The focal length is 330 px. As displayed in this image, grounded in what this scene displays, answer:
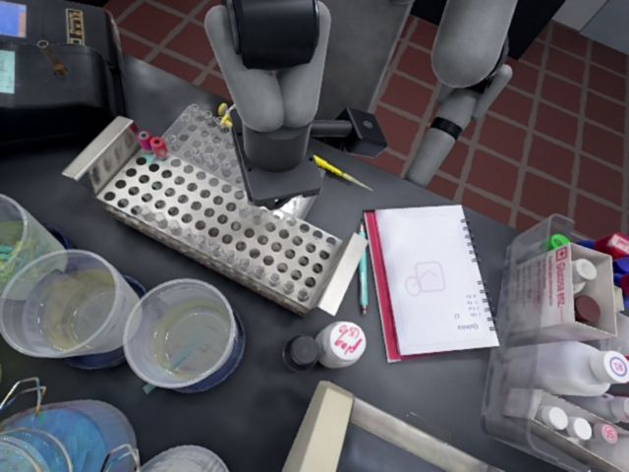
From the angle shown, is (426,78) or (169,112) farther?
(426,78)

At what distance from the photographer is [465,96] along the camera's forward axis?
2.180 ft

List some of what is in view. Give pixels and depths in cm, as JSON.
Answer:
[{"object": "open spiral notebook", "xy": [423, 250], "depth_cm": 47.3}, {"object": "cup", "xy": [80, 320], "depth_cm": 34.5}]

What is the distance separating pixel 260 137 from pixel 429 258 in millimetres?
312

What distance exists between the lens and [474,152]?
1792mm

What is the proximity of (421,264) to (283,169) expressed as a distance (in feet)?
0.863

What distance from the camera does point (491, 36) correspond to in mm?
395

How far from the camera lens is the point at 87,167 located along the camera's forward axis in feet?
1.210

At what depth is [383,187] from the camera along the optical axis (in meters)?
0.529

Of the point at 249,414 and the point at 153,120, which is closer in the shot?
the point at 249,414

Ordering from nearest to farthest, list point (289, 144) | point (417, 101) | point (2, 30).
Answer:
1. point (289, 144)
2. point (2, 30)
3. point (417, 101)

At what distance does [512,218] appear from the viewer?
1.660m

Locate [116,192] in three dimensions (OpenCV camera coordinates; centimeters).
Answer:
(-23.7, -5.2, 40.0)

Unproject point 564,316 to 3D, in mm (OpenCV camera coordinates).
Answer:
(280, 90, 375)

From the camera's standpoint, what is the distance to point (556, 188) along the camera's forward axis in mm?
1776

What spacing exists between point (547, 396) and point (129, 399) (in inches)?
18.82

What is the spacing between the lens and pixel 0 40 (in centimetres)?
44.8

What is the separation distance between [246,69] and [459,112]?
22.60 inches
